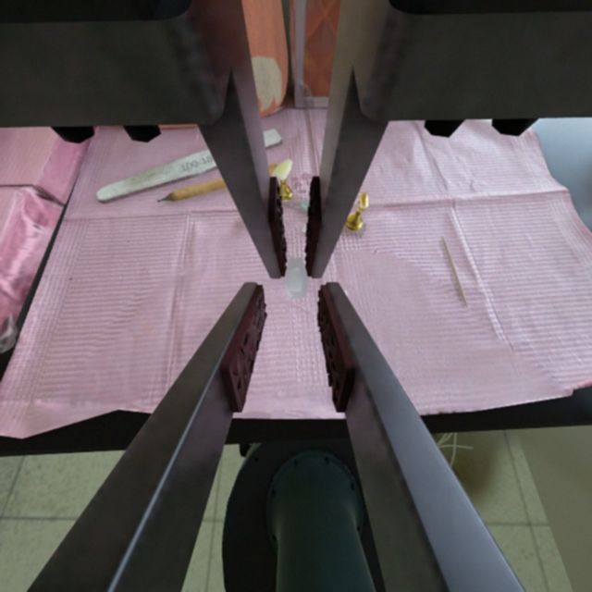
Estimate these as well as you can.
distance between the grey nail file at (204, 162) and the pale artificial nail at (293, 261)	16 cm
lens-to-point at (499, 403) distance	11 cm
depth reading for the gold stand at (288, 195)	15 cm
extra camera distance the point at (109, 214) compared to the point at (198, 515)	12 cm
